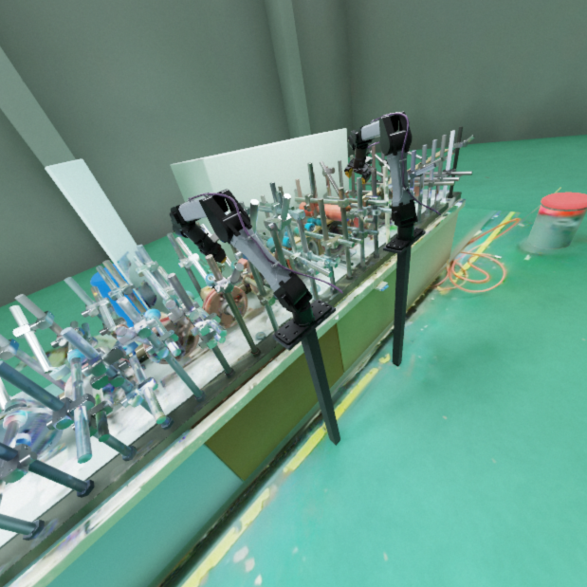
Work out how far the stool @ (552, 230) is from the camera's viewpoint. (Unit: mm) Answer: It's roughly 1997 mm from the lens.
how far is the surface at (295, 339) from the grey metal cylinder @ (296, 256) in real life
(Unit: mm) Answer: ~435 mm
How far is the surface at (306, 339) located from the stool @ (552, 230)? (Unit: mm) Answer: Looks like 2573 mm.
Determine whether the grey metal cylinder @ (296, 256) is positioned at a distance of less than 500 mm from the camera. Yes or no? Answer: no
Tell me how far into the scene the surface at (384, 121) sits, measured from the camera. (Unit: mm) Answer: I'd estimate 853 mm.
